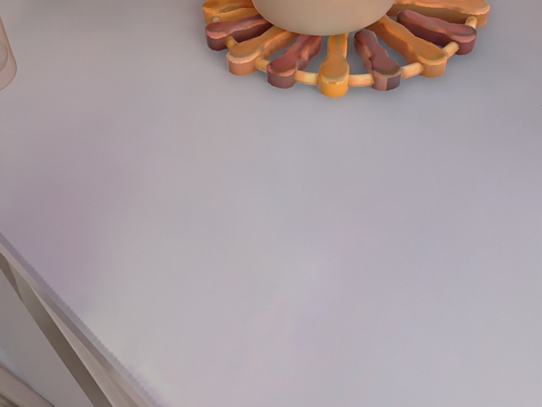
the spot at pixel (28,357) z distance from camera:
0.340 m
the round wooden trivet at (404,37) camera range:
0.334 m
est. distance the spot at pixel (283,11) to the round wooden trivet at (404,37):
0.066 m
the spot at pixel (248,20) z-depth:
0.352 m
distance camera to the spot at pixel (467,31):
0.335 m
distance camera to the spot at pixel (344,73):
0.318 m
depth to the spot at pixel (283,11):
0.329 m
